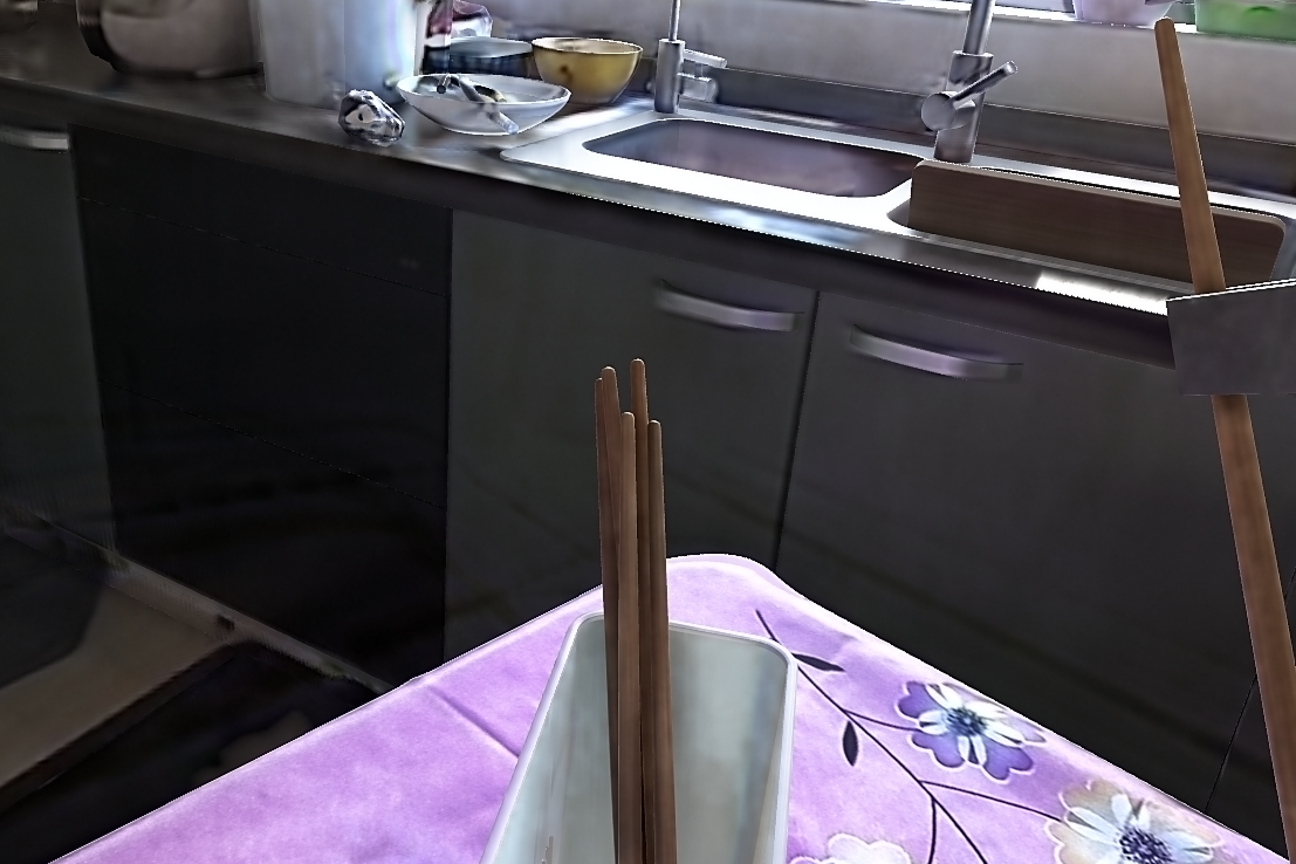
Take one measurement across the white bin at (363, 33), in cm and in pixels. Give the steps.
Actual size ≈ 24.8 cm
Edge pixels: (256, 4), (452, 11)
Size in pixels = √((452 − 256)² + (11 − 4)²) = 196 px
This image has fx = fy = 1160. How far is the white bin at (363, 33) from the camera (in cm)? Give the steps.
Distance from the camera = focal length × actual size ÷ size in pixels = 1160 × 24.8 ÷ 196 = 146.8 cm
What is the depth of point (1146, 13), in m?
1.36
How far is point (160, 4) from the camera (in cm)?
151.8
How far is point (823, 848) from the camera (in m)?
0.49
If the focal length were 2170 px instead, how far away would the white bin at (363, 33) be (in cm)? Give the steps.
Distance from the camera = focal length × actual size ÷ size in pixels = 2170 × 24.8 ÷ 196 = 274.6 cm
